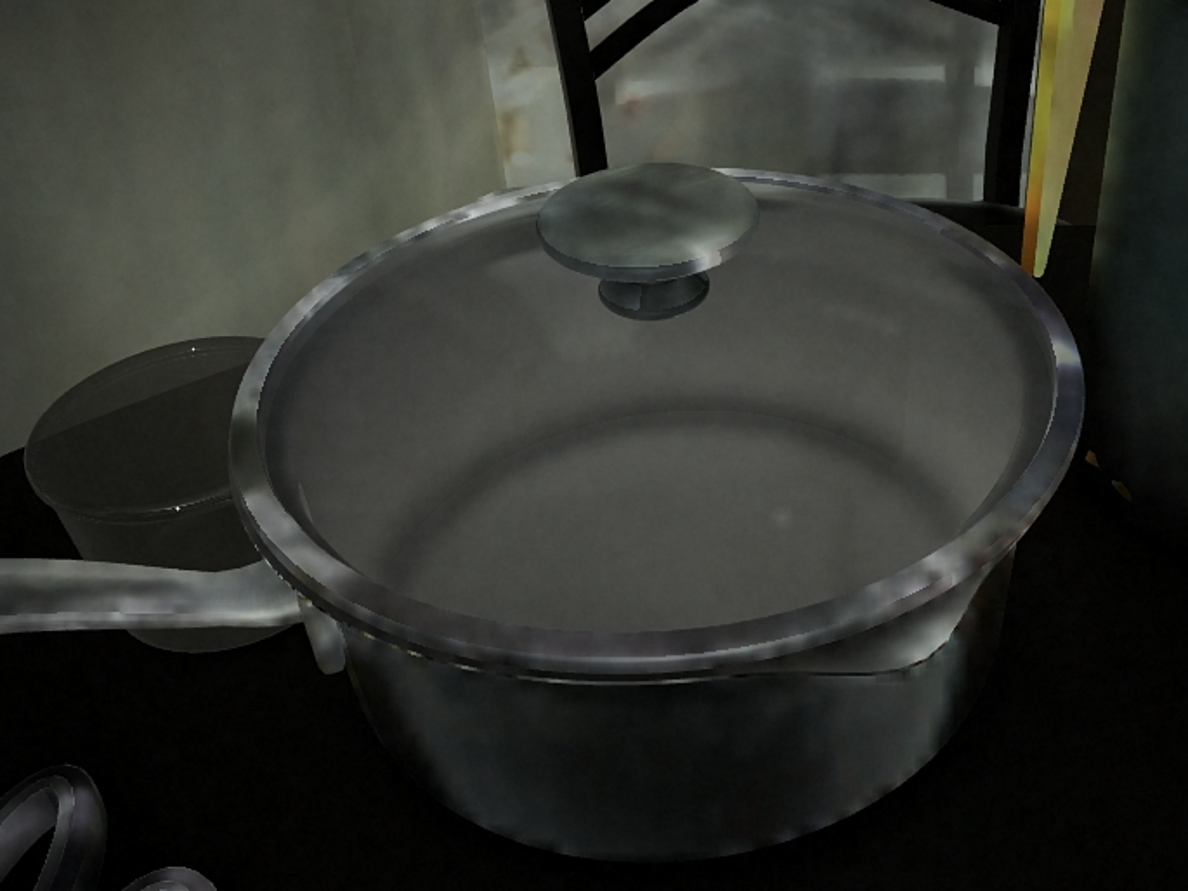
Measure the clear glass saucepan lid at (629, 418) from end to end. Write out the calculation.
True span ≈ 19.4 cm
Opposite edges: (231, 418), (1081, 418)
Span in the image = 1081 − 231 = 850 px
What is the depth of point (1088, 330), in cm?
40.8
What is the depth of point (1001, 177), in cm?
121.9
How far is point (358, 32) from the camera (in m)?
1.16
